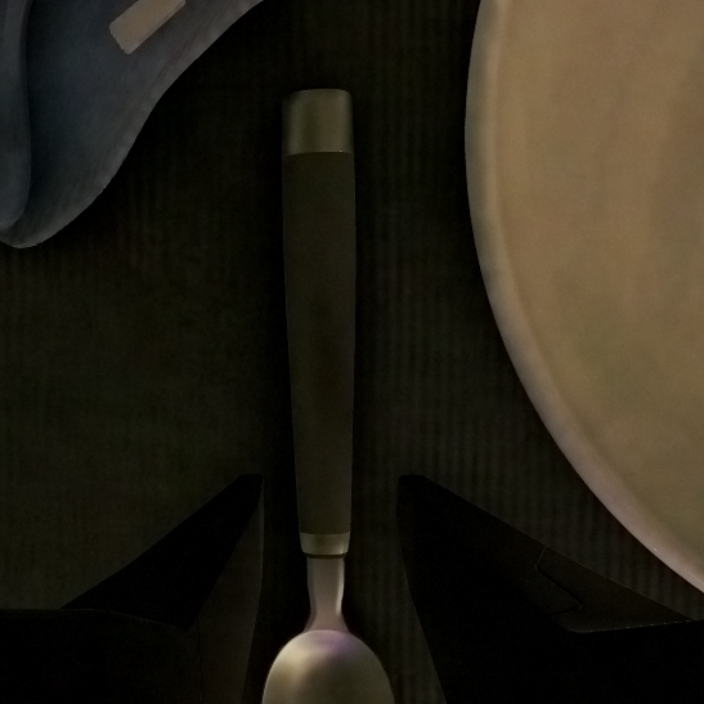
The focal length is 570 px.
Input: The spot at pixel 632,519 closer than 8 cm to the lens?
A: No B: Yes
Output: A
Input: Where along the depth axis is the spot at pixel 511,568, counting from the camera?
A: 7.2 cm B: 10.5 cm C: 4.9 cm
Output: A
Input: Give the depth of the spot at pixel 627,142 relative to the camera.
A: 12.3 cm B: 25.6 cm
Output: A
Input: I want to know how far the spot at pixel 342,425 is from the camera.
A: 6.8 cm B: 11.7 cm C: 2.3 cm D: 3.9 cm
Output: B
